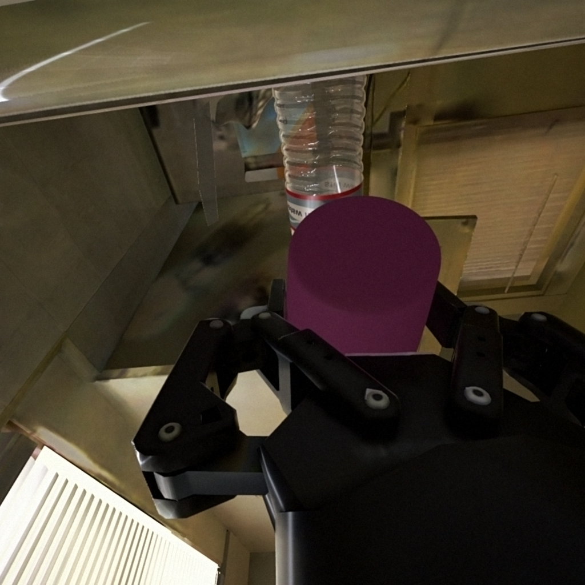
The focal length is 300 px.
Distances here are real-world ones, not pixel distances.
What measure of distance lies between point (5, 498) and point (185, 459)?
0.414m

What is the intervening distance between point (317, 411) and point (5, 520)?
439 millimetres

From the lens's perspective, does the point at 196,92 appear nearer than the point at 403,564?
No

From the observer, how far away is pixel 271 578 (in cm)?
115.1

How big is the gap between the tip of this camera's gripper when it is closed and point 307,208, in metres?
0.119

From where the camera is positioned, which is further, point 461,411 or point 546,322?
point 546,322

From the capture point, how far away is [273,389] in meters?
0.116

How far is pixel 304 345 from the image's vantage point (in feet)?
0.307

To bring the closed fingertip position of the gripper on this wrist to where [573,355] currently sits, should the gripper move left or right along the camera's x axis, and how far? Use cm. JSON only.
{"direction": "right", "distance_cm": 5.9}

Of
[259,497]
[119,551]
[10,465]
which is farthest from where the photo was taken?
[259,497]

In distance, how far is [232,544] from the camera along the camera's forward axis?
3.175 feet

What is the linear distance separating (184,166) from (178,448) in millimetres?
723

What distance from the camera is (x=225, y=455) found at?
75 millimetres

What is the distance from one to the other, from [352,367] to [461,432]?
0.029 metres

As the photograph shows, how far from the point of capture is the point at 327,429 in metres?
0.074

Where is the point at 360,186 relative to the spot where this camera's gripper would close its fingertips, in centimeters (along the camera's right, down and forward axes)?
(2.7, -9.1, 9.3)

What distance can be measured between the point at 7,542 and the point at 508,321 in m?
0.506

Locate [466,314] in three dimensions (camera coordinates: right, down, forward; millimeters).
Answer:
(68, 9, 118)

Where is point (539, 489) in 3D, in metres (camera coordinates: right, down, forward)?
(0.030, 0.024, 0.037)

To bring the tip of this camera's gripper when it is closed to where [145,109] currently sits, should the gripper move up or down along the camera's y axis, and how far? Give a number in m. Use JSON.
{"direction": "up", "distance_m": 0.364}

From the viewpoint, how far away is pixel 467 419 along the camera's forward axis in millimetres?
72

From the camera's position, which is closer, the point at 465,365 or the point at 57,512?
the point at 465,365

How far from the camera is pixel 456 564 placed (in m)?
0.033

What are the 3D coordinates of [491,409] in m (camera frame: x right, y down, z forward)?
(0.047, 0.027, 0.071)

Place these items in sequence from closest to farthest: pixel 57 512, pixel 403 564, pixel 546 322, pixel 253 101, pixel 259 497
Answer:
pixel 403 564
pixel 546 322
pixel 253 101
pixel 57 512
pixel 259 497

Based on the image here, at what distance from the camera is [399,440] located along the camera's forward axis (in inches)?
2.78

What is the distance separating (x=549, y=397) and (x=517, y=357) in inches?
0.64
